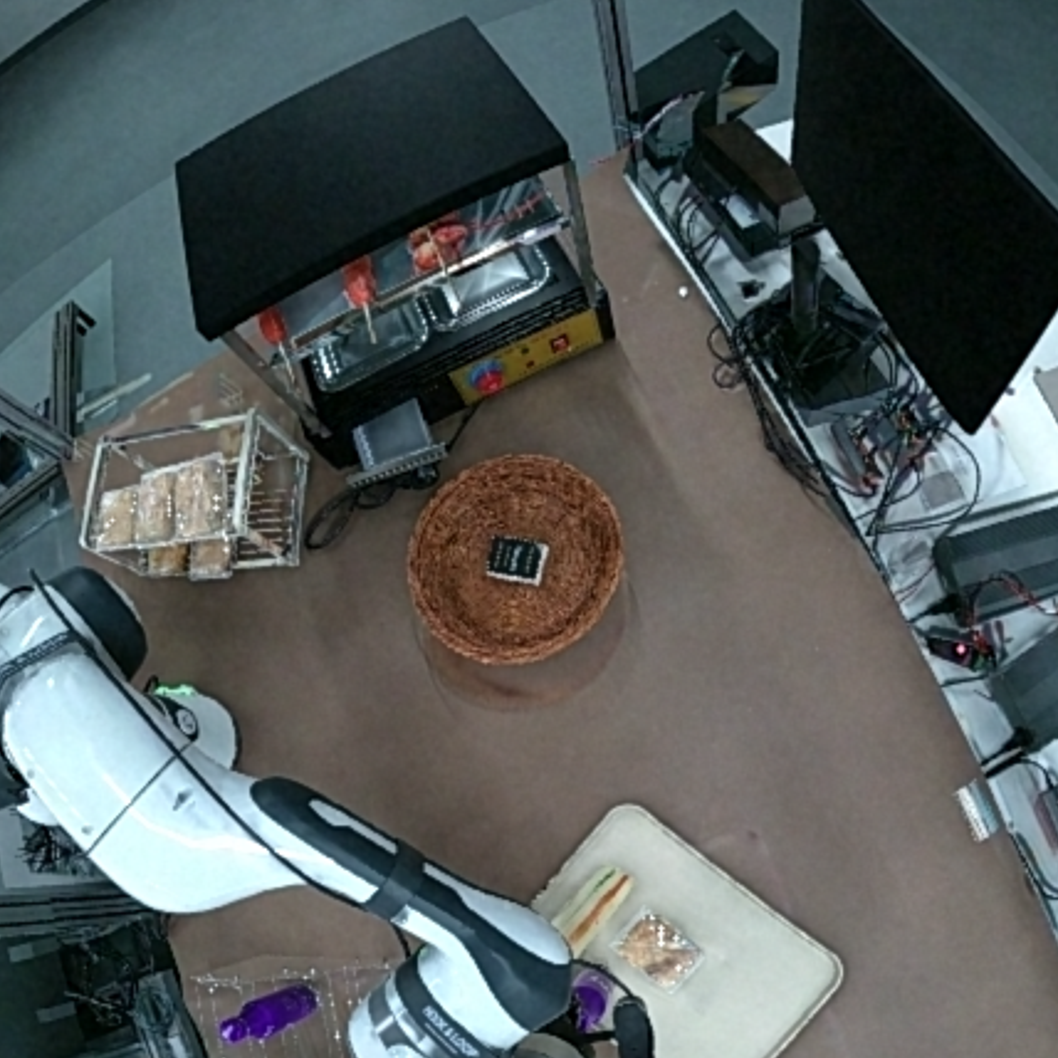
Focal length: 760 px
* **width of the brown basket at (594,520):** 29.7 centimeters
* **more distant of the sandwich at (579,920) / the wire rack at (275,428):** the wire rack
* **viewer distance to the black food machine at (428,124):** 80.3 centimeters
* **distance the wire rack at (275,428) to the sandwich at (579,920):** 80.4 centimeters
